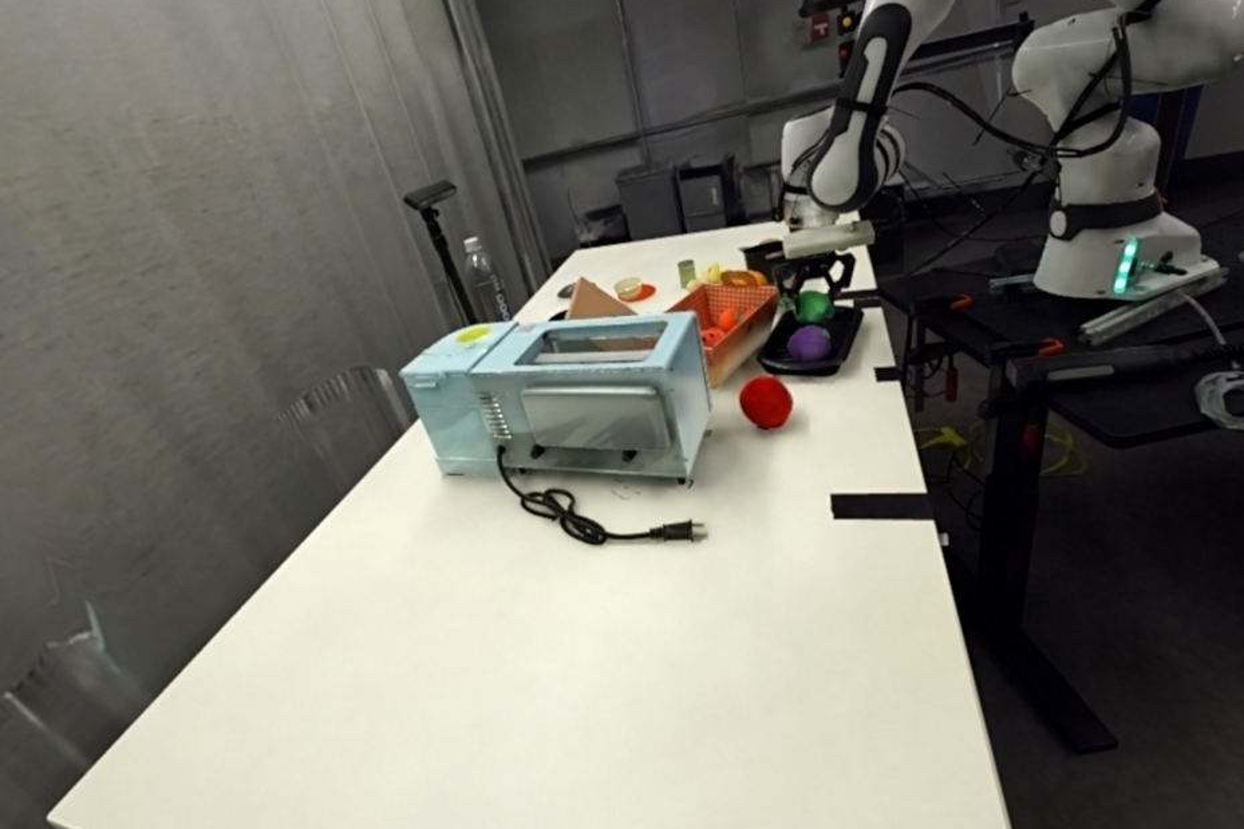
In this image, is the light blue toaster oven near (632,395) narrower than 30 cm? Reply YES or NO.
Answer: YES.
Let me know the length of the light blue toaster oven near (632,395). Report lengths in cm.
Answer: 47.4 cm.
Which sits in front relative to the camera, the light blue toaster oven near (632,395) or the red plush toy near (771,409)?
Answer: The light blue toaster oven.
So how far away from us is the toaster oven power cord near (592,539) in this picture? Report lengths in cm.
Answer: 80.0 cm.
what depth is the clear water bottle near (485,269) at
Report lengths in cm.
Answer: 128.6 cm.
